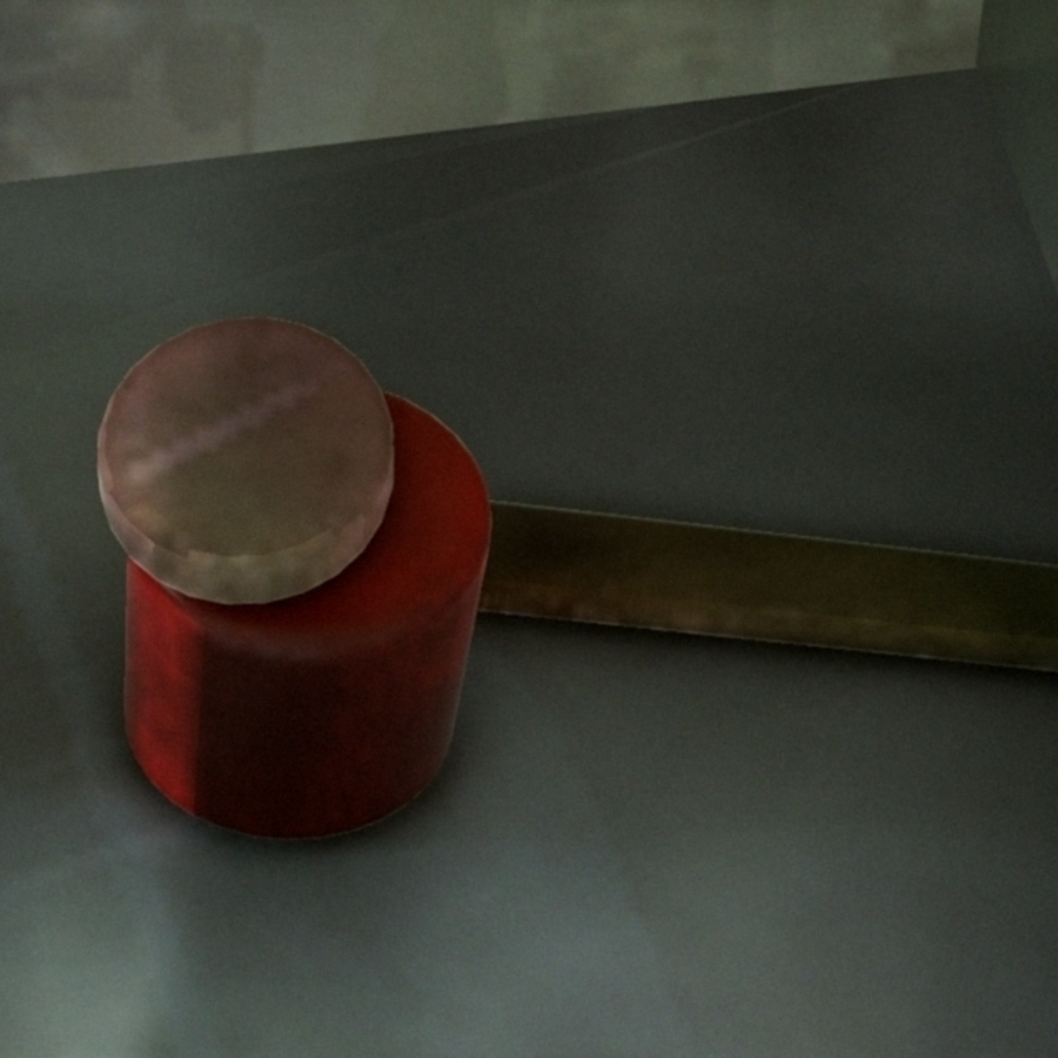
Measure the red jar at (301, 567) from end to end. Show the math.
Real size ≈ 10.2 cm
Edge pixels: (275, 318), (331, 836)
Apparent size = √((331 − 275)² + (836 − 318)²) = 521 px
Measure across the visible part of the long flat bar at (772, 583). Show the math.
Real size ≈ 2.2 cm
Edge pixels: (767, 640), (778, 533)
Apparent size = √((778 − 767)² + (640 − 533)²) = 108 px
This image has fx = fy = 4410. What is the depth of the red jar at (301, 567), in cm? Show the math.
Distance from the camera = focal length × real size / apparent size = 4410 × 10.2 / 521 = 86.3 cm
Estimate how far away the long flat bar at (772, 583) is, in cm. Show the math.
Distance from the camera = focal length × real size / apparent size = 4410 × 2.2 / 108 = 89.8 cm
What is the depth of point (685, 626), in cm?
88.5
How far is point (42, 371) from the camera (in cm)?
93.9
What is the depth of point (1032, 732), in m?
0.872
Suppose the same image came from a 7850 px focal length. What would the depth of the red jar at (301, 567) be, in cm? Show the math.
Distance from the camera = focal length × real size / apparent size = 7850 × 10.2 / 521 = 153.7 cm
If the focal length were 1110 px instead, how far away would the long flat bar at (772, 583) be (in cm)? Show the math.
Distance from the camera = focal length × real size / apparent size = 1110 × 2.2 / 108 = 22.6 cm
